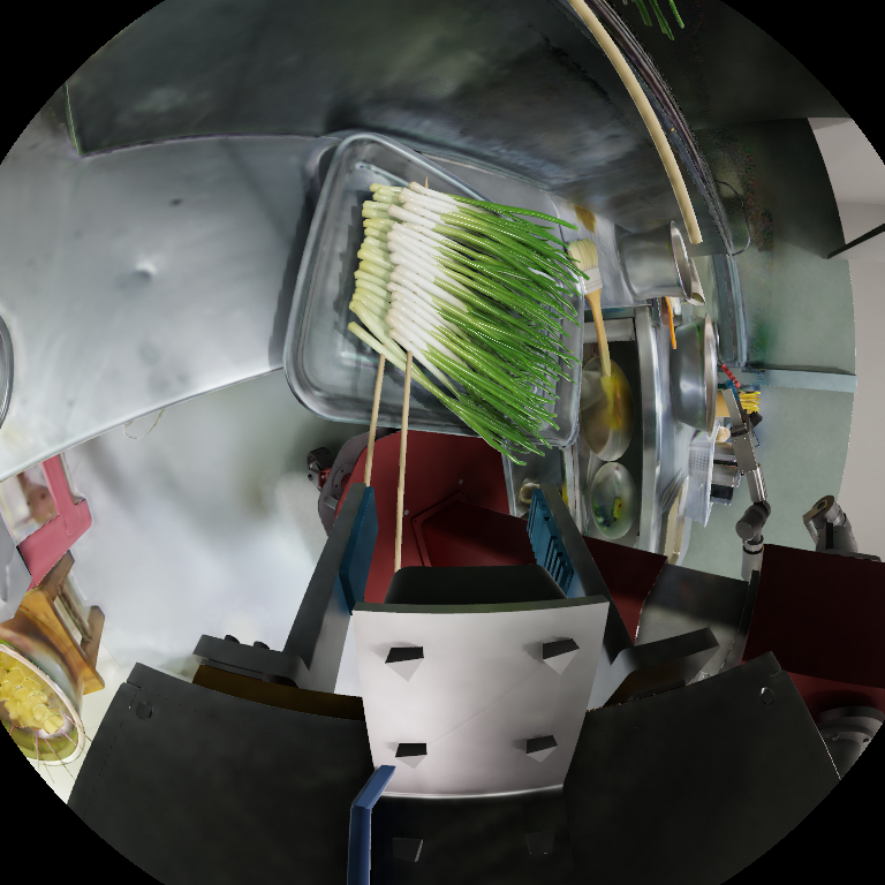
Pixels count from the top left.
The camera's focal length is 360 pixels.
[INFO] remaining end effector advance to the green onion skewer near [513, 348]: 5.2 inches
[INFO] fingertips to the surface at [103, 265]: 8.5 inches
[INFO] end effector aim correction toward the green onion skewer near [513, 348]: right: 1.8 inches, then up: 1.5 inches
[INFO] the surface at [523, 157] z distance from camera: 9.9 inches
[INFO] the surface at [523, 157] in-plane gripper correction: right: 2.8 inches, then up: 8.3 inches
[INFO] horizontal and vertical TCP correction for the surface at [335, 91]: left: 2.6 inches, then up: 8.2 inches
